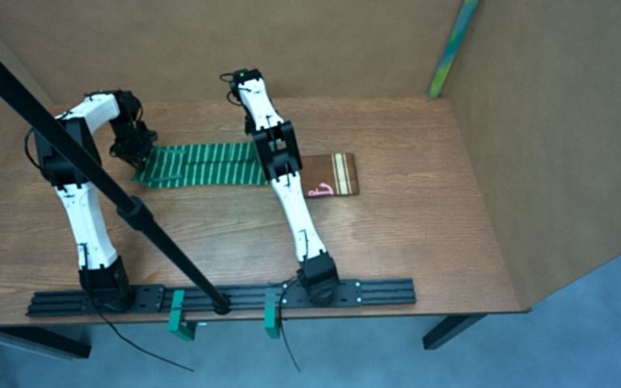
nearer of the point at 118,223 and the point at 410,366: the point at 118,223
camera depth of the point at 162,372: 151 centimeters
the point at 378,212 observed depth: 107 centimeters
the long thin multicolored strip at 471,6 distance to camera: 105 centimeters
estimated 3D distance, the long thin multicolored strip at 471,6 to the point at 92,376: 198 centimeters
distance from camera to the point at 92,376: 151 centimeters
the point at 313,145 distance from viewpoint: 122 centimeters
the point at 118,223 → the point at 378,212 length: 78 centimeters
